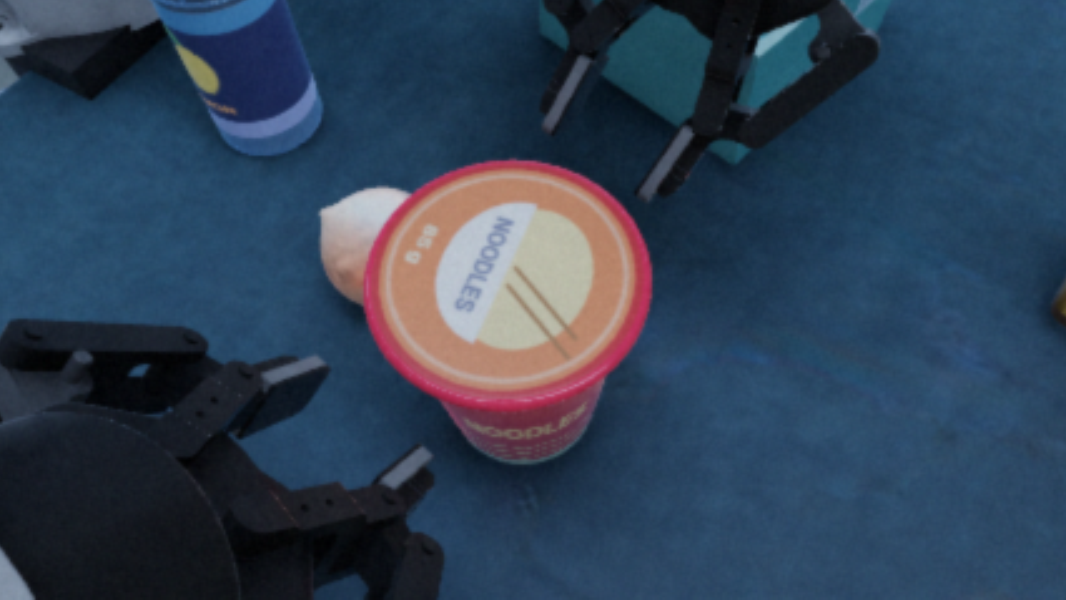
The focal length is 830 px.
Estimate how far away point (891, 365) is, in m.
0.43
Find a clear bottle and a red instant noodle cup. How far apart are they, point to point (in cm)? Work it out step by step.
Clear bottle: at (224, 36), depth ≈ 42.9 cm
Red instant noodle cup: at (497, 239), depth ≈ 32.5 cm
Difference across the image ≈ 18.1 cm
Depth difference = 42.9 - 32.5 = 10.4 cm
Distance = √(difference across the image² + depth difference²) = √(18.1² + 10.4²) = 20.9 cm
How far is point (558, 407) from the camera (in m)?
0.33
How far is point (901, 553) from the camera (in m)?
0.38
